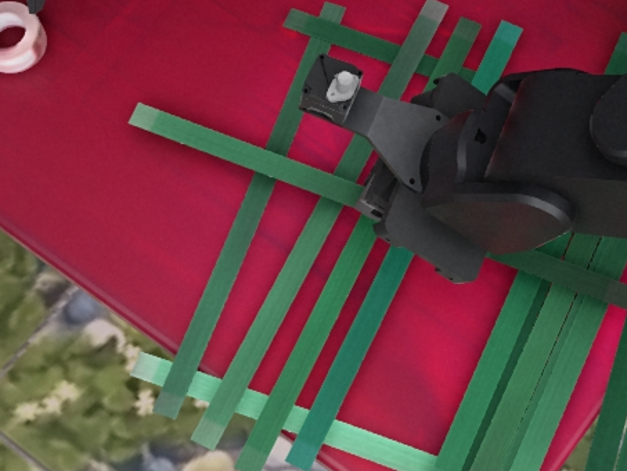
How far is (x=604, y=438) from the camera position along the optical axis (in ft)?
2.216

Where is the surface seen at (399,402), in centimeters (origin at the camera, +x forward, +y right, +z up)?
(68.9, 5.2, -10.1)

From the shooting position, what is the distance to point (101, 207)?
0.738 m

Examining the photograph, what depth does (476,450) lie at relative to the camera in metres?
0.672

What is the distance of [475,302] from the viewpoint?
708 mm

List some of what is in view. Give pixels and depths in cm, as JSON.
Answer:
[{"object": "green strip", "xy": [339, 184], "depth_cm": 71.6}]

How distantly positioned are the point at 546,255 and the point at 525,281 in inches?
0.83

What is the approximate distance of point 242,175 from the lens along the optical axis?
74.2 cm

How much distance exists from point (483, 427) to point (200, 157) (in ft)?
0.824

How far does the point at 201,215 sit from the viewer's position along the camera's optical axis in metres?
0.734

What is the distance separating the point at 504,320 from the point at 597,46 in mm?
208

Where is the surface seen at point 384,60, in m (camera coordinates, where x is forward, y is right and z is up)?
(0.763, 0.047, 0.118)

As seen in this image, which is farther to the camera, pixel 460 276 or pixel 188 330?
pixel 188 330

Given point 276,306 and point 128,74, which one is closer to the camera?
point 276,306

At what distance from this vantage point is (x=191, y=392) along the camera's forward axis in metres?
0.695

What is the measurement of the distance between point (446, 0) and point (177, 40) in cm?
18.5

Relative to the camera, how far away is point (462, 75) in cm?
75.7

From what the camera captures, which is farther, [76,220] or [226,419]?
[76,220]
